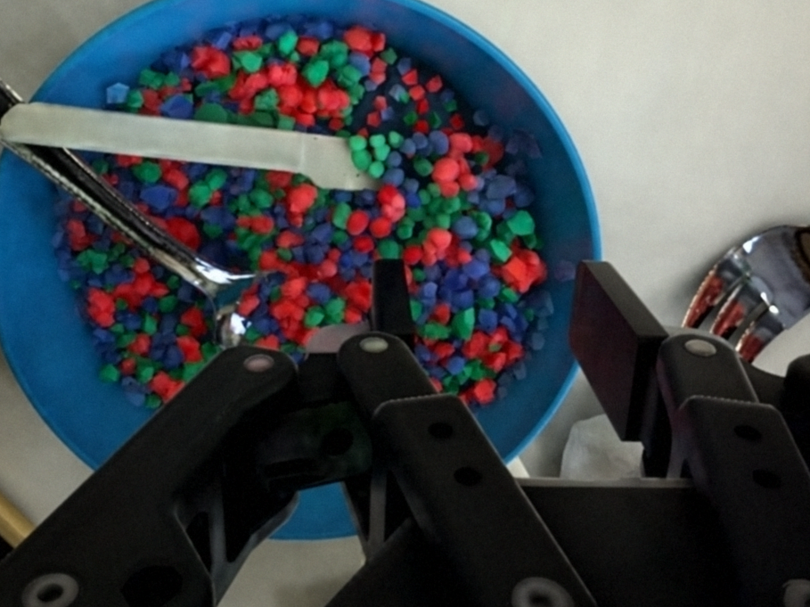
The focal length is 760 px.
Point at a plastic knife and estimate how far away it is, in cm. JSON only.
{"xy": [202, 137], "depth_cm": 20.7}
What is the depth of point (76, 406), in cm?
23.9
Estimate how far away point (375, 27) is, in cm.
21.3
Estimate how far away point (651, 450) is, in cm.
13.0
